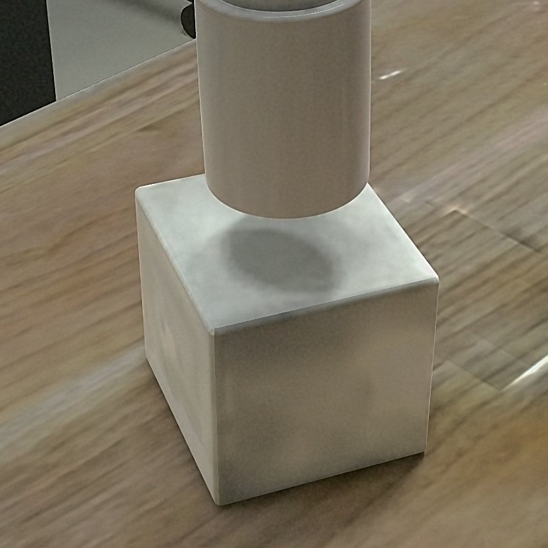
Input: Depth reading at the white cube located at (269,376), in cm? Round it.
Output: 32
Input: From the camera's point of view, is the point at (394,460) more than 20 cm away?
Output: Yes
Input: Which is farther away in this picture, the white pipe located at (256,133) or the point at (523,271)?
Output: point at (523,271)
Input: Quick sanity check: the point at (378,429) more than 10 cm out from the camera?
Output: Yes
